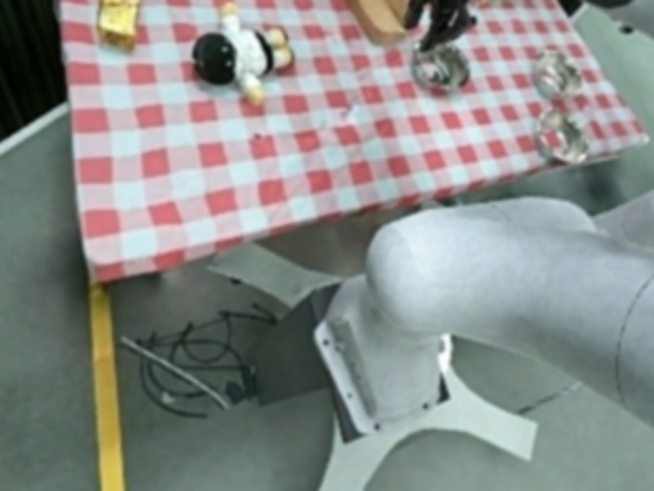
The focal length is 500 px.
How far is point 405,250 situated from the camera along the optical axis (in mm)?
425

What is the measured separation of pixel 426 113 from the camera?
97.0 cm

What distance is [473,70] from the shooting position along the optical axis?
1.045m

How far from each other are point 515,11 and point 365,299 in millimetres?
931

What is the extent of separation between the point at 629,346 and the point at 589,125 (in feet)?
3.246

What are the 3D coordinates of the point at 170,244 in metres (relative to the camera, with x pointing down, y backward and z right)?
(-0.015, -0.766, -0.212)

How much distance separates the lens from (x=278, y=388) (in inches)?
45.13

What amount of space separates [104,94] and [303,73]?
33.1 cm

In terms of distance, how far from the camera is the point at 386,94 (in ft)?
3.136

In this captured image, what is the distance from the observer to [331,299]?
2.584 ft

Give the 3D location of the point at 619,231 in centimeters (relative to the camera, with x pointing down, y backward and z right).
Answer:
(-2.9, -83.1, 52.3)

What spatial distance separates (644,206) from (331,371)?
57.5 centimetres

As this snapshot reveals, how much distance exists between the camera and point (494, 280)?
0.388 metres

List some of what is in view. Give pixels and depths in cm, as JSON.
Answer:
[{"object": "gold snack pack", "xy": [121, 13], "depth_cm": 80.0}, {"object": "brown paper box", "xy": [382, 22], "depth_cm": 100.3}]

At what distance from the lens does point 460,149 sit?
3.159 feet
